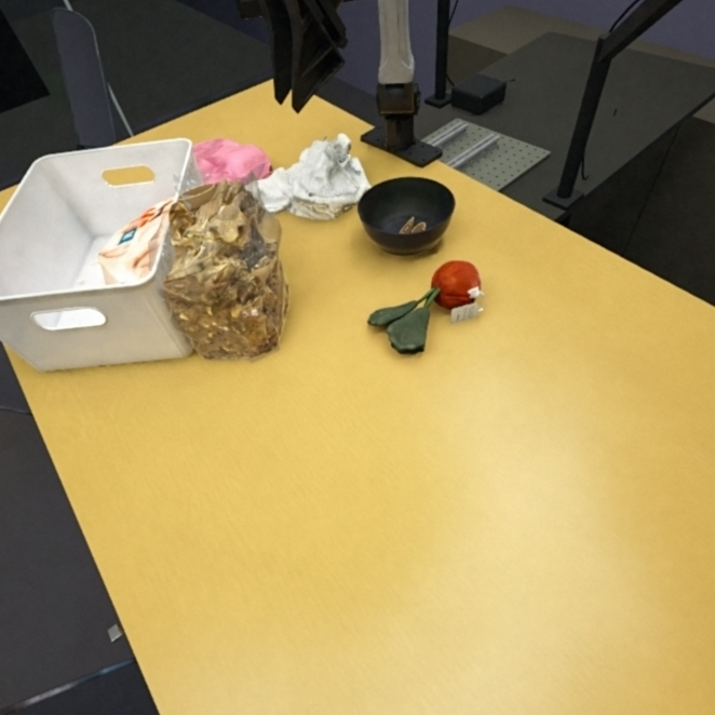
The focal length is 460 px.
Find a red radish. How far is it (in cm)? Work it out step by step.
Pixel: (462, 277)
Endpoints: (388, 338), (479, 276)
Size in pixels = sqrt((479 - 388)^2 + (338 - 276)^2) = 110 px
Actual size: about 17.1 cm
Depth = focal length * actual size / size in pixels = 460 * 17.1 / 110 = 71.5 cm
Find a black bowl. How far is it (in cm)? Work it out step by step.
Pixel: (381, 223)
Endpoints: (358, 216), (452, 216)
Size in pixels = 452 - 358 = 94 px
Actual size: about 16.5 cm
Depth = focal length * actual size / size in pixels = 460 * 16.5 / 94 = 80.7 cm
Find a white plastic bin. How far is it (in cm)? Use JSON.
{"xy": [49, 322], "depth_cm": 79.5}
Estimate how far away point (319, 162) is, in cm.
86.9
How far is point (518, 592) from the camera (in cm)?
50.6
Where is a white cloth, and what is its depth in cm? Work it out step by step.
Pixel: (338, 188)
Endpoints: (299, 160), (337, 218)
Size in pixels = sqrt((337 - 299)^2 + (218 - 160)^2) = 69 px
Actual size: about 13.9 cm
Depth = focal length * actual size / size in pixels = 460 * 13.9 / 69 = 92.7 cm
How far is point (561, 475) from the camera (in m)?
0.575
